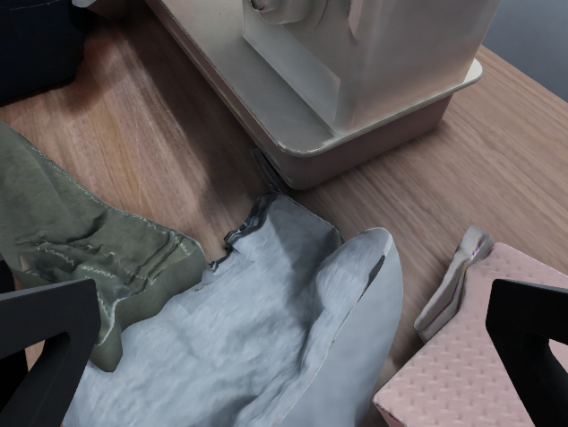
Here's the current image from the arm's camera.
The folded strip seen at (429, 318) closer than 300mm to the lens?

yes

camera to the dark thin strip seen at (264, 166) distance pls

305mm

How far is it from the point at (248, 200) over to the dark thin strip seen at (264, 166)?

33mm

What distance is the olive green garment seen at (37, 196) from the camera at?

265mm

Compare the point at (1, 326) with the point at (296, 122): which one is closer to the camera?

the point at (1, 326)

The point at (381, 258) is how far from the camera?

196mm

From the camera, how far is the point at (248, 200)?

290mm

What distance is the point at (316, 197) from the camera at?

293mm

